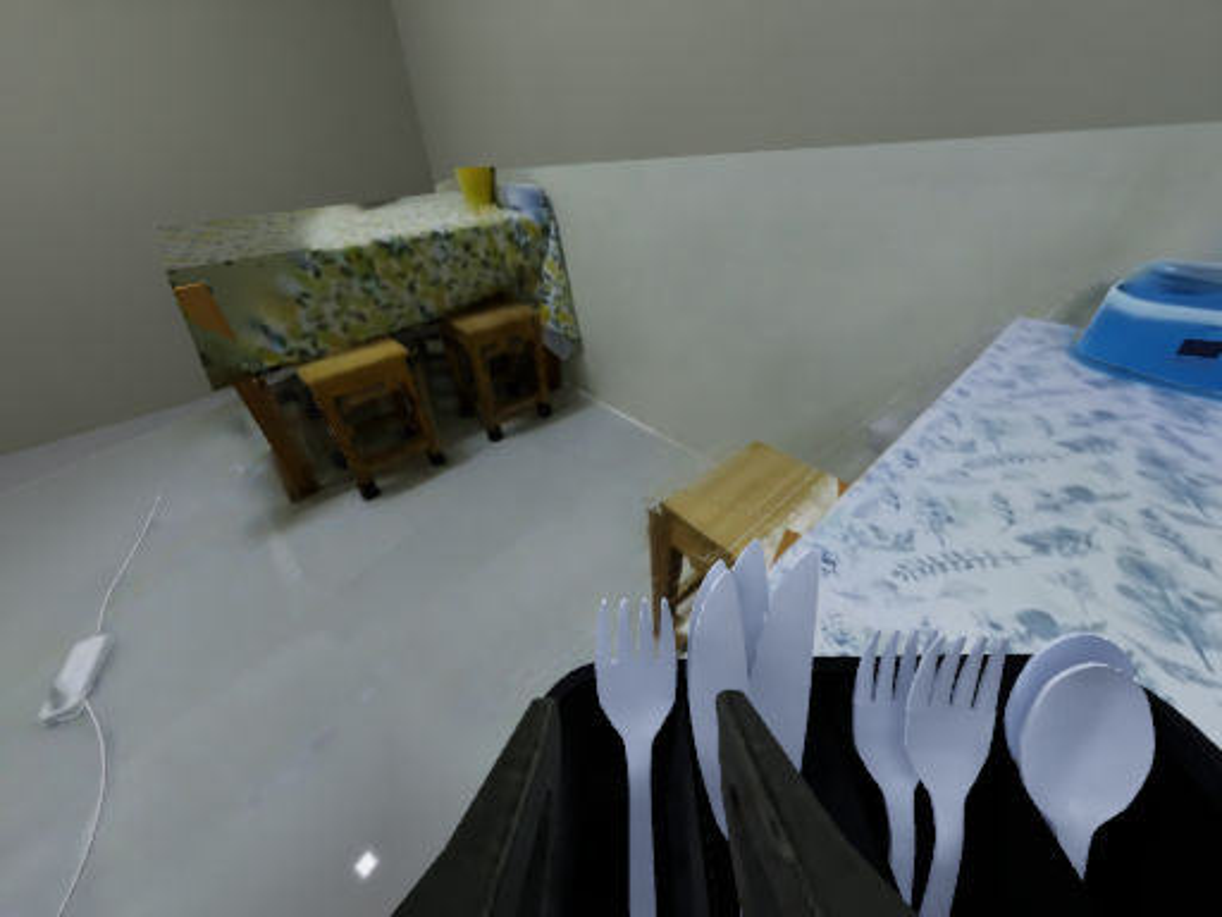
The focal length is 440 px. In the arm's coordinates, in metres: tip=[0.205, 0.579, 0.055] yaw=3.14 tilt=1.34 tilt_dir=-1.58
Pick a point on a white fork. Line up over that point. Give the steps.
White fork: at (884, 727)
Where the gripper would land: (635, 816)
Gap right in the picture ~ 0.076 m
Gap up in the picture ~ 0.014 m
Picture right, in the arm's axes = (cos(yaw), sin(yaw)) = (cos(3.14), sin(3.14)) = (-1.000, 0.002)
Picture up, in the arm's axes = (-sin(yaw), cos(yaw)) = (-0.002, -1.000)
Move = gap right * picture right + gap up * picture up = 0.076 * (-1.000, 0.002) + 0.014 * (-0.002, -1.000) = (-0.076, -0.014) m
New position = tip + move = (0.205, 0.579) + (-0.076, -0.014) = (0.129, 0.565) m
Length of the move = sqrt((-0.076)**2 + (-0.014)**2) = 0.077 m
Lined up before the move (within 0.02 m)? 0.077 >= 0.02, so no
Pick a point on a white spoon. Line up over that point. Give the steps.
White spoon: at (1082, 712)
Where the gripper would land: (635, 816)
Gap right in the picture ~ 0.126 m
Gap up in the picture ~ 0.013 m
Picture right, in the arm's axes = (cos(yaw), sin(yaw)) = (cos(3.14), sin(3.14)) = (-1.000, 0.002)
Picture up, in the arm's axes = (-sin(yaw), cos(yaw)) = (-0.002, -1.000)
Move = gap right * picture right + gap up * picture up = 0.126 * (-1.000, 0.002) + 0.013 * (-0.002, -1.000) = (-0.126, -0.013) m
New position = tip + move = (0.205, 0.579) + (-0.126, -0.013) = (0.079, 0.566) m
Length of the move = sqrt((-0.126)**2 + (-0.013)**2) = 0.127 m
Lined up before the move (within 0.02 m)? 0.127 >= 0.02, so no
